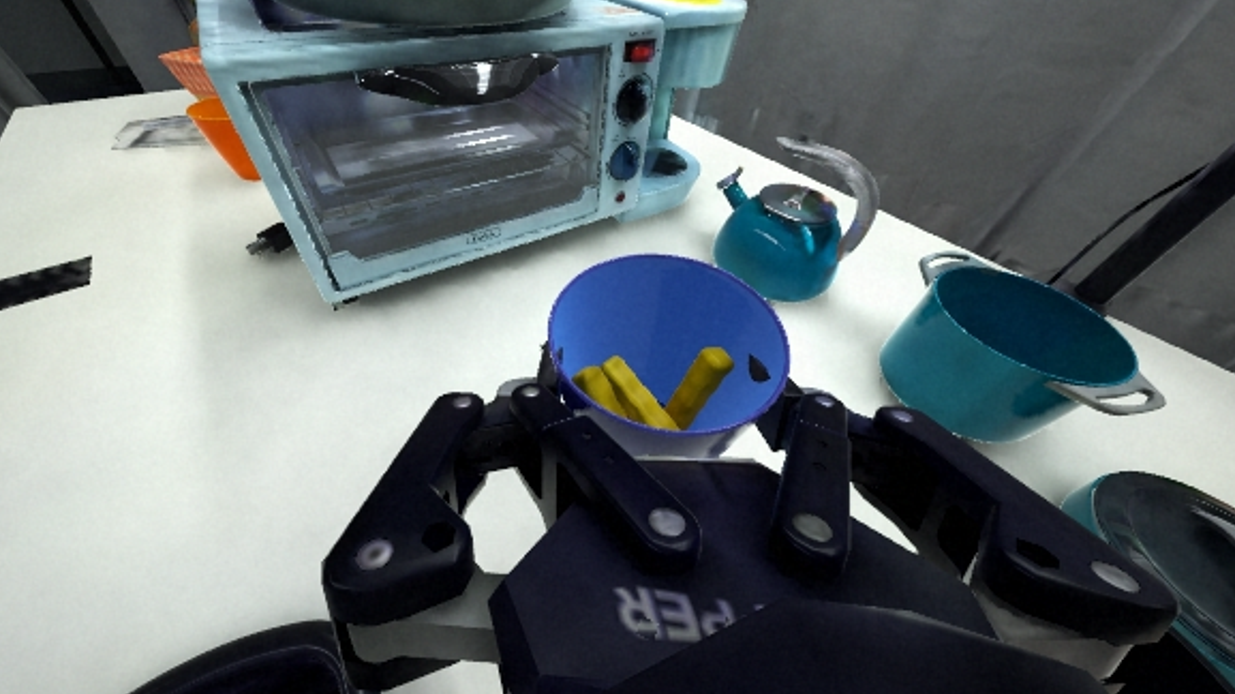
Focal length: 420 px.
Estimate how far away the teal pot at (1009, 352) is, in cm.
31.6
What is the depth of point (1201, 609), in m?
0.213
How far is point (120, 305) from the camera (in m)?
0.364
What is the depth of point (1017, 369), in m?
0.258
